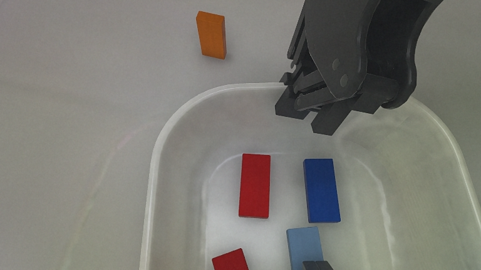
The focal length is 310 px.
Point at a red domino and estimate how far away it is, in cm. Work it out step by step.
Position in the image: (256, 168)
Edge pixels: (253, 218), (257, 154)
Size in the image = √((257 - 253)² + (218 - 154)²) = 64 px
Real size ≈ 4.3 cm
Depth = focal length × real size / size in the image = 310 × 4.3 / 64 = 20.8 cm
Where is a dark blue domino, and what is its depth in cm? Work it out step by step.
Position in the image: (317, 184)
Edge pixels: (318, 158), (324, 223)
Size in the image = √((324 - 318)² + (223 - 158)²) = 65 px
Real size ≈ 4.3 cm
Depth = focal length × real size / size in the image = 310 × 4.3 / 65 = 20.5 cm
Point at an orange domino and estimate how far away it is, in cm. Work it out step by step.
Position in the image: (212, 36)
Edge pixels: (199, 36), (225, 34)
Size in the image = √((225 - 199)² + (36 - 34)²) = 26 px
Real size ≈ 2.0 cm
Depth = focal length × real size / size in the image = 310 × 2.0 / 26 = 23.8 cm
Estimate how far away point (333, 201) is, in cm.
20.3
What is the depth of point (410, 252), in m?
0.19
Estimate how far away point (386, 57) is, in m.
0.12
